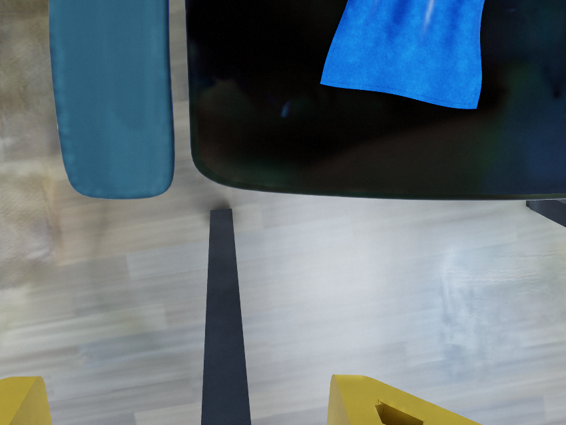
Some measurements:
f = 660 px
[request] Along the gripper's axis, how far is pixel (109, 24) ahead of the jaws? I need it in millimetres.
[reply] 409 mm ahead.
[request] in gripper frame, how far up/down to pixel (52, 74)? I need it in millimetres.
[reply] For the arm to point straight at pixel (52, 74), its up/down shift in the end effector's frame is 123 mm down.
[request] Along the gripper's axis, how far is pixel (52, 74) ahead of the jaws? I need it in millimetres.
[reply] 402 mm ahead.
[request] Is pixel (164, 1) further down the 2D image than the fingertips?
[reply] No.
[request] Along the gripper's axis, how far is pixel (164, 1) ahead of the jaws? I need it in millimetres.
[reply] 421 mm ahead.
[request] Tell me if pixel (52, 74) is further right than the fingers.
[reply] no
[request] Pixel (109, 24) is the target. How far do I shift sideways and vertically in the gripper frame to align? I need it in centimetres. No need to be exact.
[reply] The gripper should go 8 cm to the left and 9 cm down.
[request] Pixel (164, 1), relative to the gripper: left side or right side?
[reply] Left!
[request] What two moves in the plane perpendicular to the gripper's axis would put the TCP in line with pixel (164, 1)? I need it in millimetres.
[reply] To line the gripper up with pixel (164, 1) in its own frame, it should move 40 mm to the left and 72 mm down.
